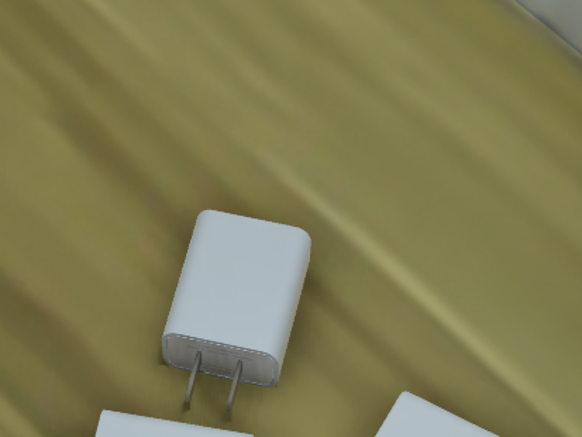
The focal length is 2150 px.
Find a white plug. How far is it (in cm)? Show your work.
Pixel: (233, 333)
Endpoints: (215, 376), (257, 218)
Apparent span = √((257 - 215)² + (376 - 218)²) = 163 px
Real span ≈ 5.0 cm
Depth = focal length × real span / apparent span = 2150 × 5.0 / 163 = 66.0 cm
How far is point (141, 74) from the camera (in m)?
0.720
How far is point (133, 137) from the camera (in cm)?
70.8
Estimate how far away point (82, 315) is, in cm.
67.6
